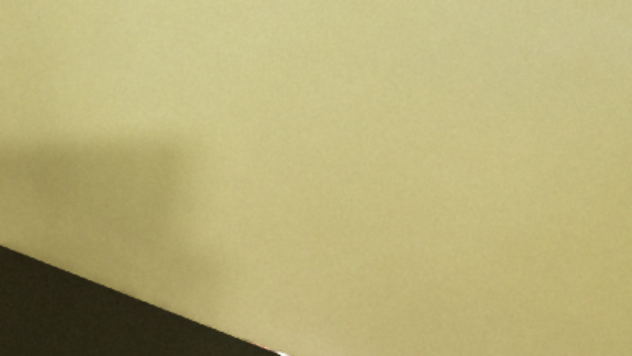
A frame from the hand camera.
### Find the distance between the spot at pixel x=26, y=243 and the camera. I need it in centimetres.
48.8 cm

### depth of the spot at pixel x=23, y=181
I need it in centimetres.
45.9 cm

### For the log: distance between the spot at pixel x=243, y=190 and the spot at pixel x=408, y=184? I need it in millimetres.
68 mm

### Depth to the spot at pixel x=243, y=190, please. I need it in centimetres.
40.8 cm

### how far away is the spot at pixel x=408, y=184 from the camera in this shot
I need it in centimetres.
37.3 cm

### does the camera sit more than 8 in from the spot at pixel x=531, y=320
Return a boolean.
true

